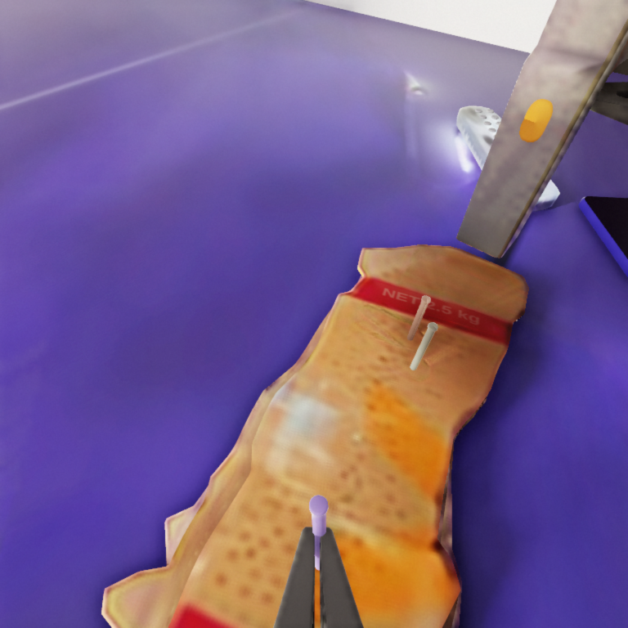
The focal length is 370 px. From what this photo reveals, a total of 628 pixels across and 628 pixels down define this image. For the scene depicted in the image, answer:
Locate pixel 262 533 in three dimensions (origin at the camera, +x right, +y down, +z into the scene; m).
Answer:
(-0.022, 0.094, 0.158)

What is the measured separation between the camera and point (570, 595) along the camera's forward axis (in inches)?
6.36

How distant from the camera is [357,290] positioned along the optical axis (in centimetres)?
24.4

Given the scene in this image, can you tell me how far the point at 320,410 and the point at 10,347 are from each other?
0.199 m

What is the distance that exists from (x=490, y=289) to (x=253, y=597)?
0.225m

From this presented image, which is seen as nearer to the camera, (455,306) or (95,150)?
(455,306)

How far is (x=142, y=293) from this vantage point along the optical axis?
261 millimetres

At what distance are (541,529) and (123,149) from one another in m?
0.460

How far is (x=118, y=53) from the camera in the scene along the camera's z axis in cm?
55.5

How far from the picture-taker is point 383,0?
711 mm

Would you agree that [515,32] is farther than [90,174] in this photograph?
Yes

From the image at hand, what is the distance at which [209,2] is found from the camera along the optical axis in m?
0.759

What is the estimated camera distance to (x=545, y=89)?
0.104 meters

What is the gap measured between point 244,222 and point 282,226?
3.3cm

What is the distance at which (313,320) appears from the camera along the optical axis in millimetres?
252

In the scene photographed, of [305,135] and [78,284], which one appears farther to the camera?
[305,135]

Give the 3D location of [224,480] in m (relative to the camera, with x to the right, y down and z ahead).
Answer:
(-0.043, 0.079, 0.176)

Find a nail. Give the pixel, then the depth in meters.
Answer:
(419, 352), 0.195 meters
